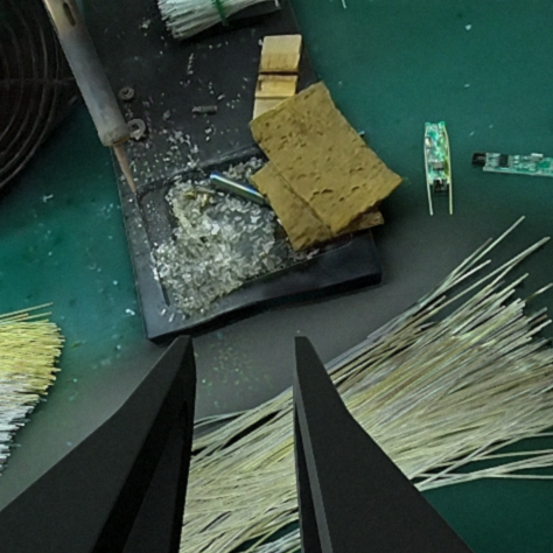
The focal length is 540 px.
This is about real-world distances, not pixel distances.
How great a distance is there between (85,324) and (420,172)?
0.530 feet

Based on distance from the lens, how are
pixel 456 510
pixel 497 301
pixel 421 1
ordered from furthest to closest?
pixel 421 1 → pixel 497 301 → pixel 456 510

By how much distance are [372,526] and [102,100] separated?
0.135 m

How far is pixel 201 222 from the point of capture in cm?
23.7

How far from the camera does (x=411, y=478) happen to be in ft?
0.628

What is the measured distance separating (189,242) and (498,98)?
152mm

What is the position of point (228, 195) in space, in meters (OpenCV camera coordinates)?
(-0.021, -0.035, 0.241)

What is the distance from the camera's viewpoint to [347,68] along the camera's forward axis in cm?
26.7

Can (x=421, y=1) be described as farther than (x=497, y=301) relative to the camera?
Yes

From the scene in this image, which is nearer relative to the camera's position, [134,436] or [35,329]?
[134,436]

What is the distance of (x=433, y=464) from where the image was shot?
19.0 centimetres

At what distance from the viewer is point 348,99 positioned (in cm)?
26.0

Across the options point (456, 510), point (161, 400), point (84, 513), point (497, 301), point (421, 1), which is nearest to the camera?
point (84, 513)

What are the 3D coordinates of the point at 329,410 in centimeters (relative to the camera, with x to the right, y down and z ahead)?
(0.9, 2.3, 9.2)

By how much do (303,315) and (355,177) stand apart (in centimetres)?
5.9

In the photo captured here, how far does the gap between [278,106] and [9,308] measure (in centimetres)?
15.0

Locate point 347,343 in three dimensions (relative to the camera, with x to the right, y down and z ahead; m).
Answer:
(0.029, 0.027, 0.218)

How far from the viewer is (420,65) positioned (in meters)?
0.261

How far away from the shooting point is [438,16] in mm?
270

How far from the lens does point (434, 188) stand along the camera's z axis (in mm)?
233

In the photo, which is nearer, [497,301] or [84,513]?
[84,513]

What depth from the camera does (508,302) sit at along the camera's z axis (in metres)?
0.215

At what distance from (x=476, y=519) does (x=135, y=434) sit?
0.499 feet
